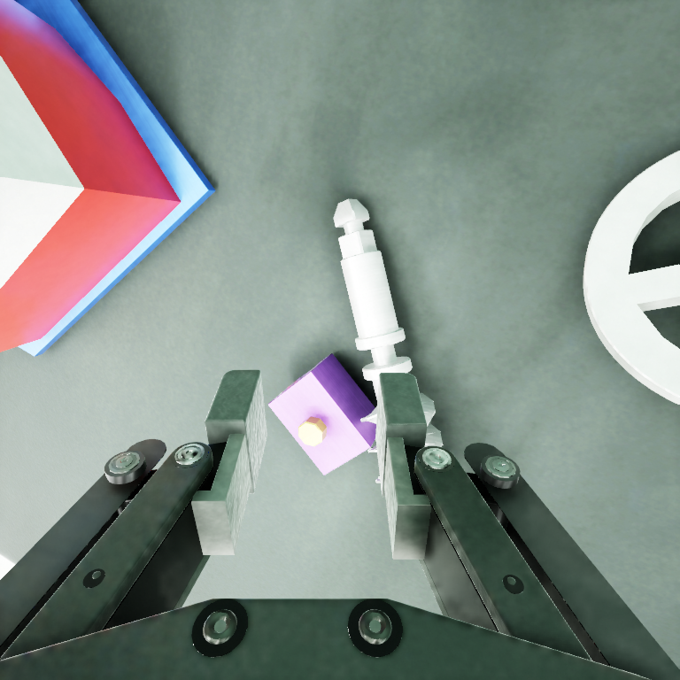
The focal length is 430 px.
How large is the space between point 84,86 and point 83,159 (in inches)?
1.58

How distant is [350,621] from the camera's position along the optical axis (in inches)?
1.74

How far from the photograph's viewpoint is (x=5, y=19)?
0.430ft

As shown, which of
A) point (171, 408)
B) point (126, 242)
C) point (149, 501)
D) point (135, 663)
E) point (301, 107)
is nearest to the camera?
point (135, 663)

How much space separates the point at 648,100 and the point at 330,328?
117 mm

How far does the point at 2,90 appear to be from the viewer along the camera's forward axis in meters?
0.112

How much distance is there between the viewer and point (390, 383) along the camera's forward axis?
8.9 centimetres

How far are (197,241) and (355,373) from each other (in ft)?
0.274

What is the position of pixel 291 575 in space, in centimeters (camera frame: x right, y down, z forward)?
(-2.4, 11.6, 21.1)

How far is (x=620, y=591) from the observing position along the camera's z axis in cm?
15.6

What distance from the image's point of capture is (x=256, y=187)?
0.524ft

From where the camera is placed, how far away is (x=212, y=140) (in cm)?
16.0

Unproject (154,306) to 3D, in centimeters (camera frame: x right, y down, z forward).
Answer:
(-8.3, -1.5, 19.2)

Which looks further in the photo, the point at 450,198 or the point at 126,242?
the point at 126,242

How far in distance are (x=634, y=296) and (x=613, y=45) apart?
68 mm

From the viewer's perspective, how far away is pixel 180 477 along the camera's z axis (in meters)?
0.066

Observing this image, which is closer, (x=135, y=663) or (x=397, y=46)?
(x=135, y=663)

